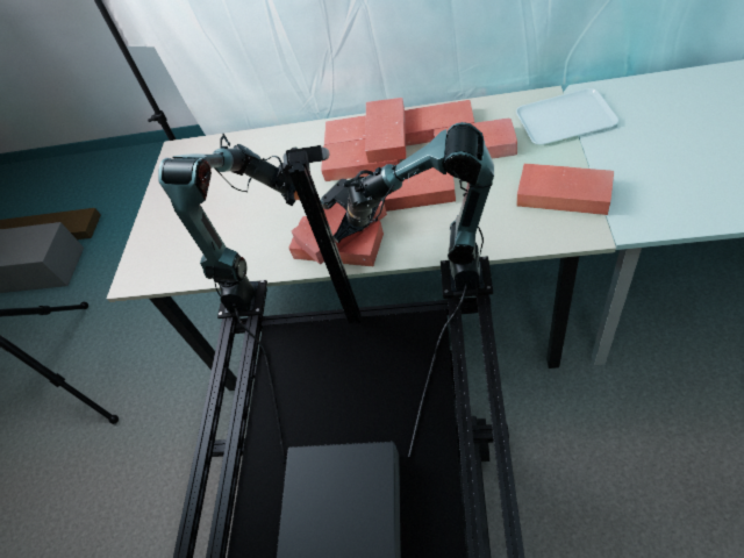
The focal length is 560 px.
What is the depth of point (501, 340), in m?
2.161
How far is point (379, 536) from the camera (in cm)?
105.7
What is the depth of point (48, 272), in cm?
267.6
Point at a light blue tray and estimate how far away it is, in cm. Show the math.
Position in the image: (566, 115)
Edge pixels: (524, 127), (608, 105)
Size in the image = sqrt((608 - 524)^2 + (127 - 105)^2) = 87 px
True size ≈ 26.3 cm
Distance = focal length * true size / size in the image = 560 * 26.3 / 87 = 169.3 cm
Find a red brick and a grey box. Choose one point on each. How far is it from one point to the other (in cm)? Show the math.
Red brick: pixel (383, 113), depth ≈ 175.4 cm
Grey box: pixel (30, 264), depth ≈ 262.7 cm
Difference across the image ≈ 169.6 cm
Depth difference = 262.7 - 175.4 = 87.3 cm
Total distance = sqrt(difference across the image^2 + depth difference^2) = sqrt(169.6^2 + 87.3^2) = 190.7 cm
